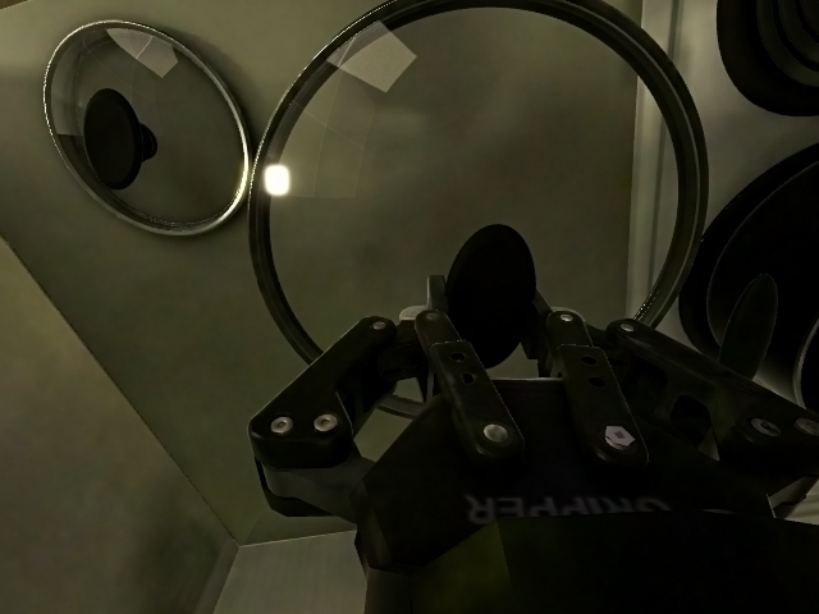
Input: The glass lid at pixel (122, 117): offset from the fingertips, in the hand frame?
Output: The fingertips need to go 218mm to the left, 71mm up and 109mm forward.
